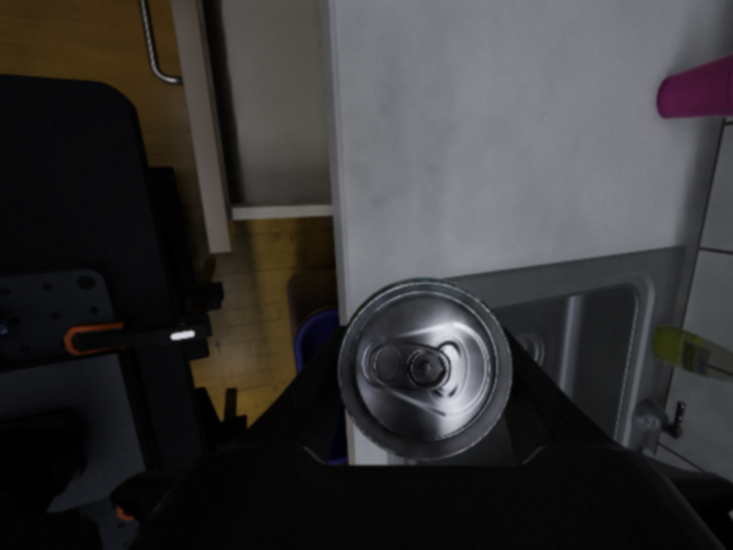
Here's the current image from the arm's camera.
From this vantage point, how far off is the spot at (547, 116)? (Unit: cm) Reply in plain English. It's 38.1 cm away.
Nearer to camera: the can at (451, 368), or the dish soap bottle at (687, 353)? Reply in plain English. The can is nearer.
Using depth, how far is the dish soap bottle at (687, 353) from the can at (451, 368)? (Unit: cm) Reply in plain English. Just about 62.9 cm.
